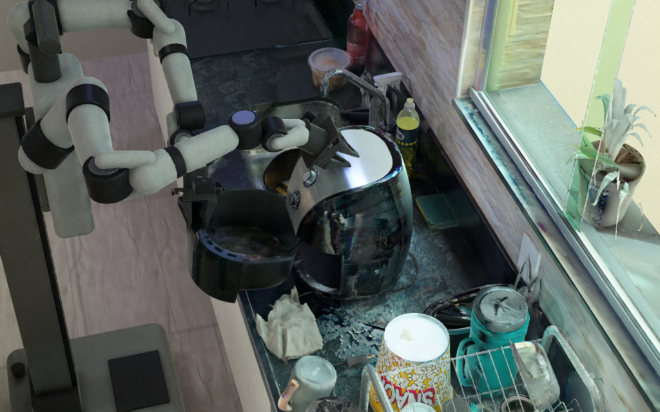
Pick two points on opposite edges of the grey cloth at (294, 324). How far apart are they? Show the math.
Actual size ≈ 12.8 cm
Endpoints: (264, 344), (312, 313)
Size in pixels = √((312 − 264)² + (344 − 313)²) = 57 px
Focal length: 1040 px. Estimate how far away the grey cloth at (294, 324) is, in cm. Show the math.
Distance from the camera = focal length × actual size / size in pixels = 1040 × 12.8 / 57 = 233.5 cm
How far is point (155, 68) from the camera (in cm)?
381.1
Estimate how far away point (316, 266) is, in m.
2.36
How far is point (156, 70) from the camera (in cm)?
377.6
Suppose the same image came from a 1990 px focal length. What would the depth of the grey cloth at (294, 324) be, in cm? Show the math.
Distance from the camera = focal length × actual size / size in pixels = 1990 × 12.8 / 57 = 446.9 cm
